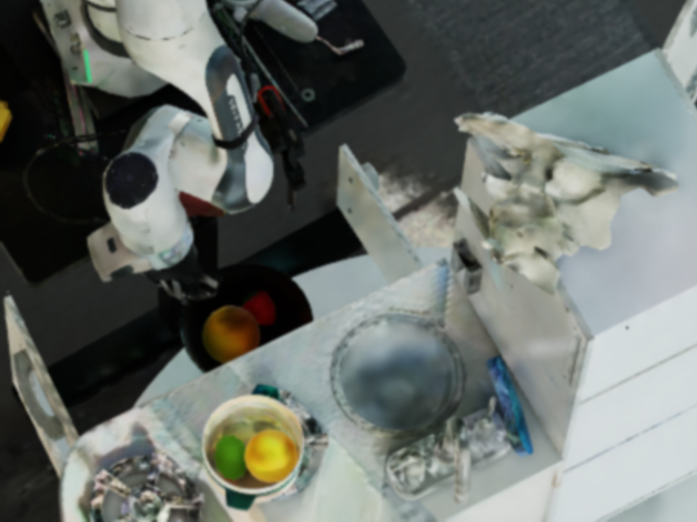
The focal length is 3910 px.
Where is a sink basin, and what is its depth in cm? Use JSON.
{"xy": [376, 360], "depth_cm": 484.5}
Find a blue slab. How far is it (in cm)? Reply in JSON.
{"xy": [516, 430], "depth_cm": 469.6}
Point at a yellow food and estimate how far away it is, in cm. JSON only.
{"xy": [267, 461], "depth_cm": 463.8}
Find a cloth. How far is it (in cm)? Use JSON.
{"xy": [587, 180], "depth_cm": 441.7}
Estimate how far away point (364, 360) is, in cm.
483.6
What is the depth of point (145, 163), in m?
4.807
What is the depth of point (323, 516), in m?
4.707
